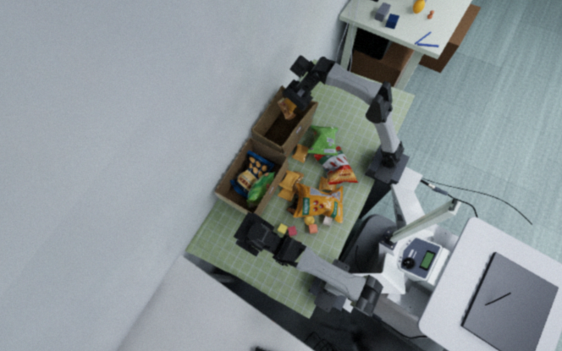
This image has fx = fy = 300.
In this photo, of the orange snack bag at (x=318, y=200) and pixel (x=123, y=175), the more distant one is the orange snack bag at (x=318, y=200).
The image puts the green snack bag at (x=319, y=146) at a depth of 143 centimeters.
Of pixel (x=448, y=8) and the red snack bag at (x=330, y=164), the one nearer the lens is the red snack bag at (x=330, y=164).
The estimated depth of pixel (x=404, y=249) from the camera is 132 centimeters.
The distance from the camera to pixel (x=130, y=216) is 86 centimeters.
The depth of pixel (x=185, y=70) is 78 centimeters.
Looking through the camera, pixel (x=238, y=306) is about 125 centimeters away.
